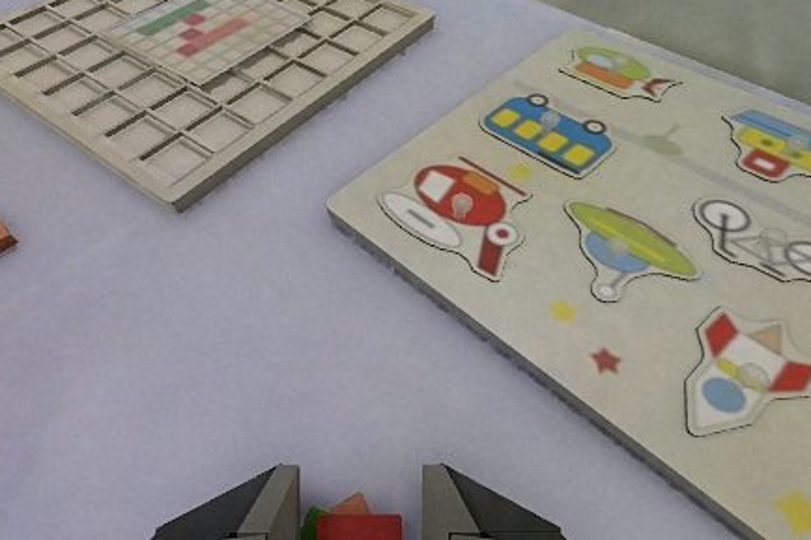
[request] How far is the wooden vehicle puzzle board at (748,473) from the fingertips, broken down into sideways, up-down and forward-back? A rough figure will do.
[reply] Right 0.12 m, up 0.00 m and forward 0.02 m.
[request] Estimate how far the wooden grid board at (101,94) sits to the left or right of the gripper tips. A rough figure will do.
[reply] Left 0.14 m.
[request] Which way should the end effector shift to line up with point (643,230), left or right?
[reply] Right.
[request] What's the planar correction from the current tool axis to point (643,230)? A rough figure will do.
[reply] Right 0.12 m and up 0.09 m.
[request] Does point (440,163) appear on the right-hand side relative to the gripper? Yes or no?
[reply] Yes.
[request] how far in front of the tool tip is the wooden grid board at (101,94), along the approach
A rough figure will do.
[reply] Approx. 0.12 m.
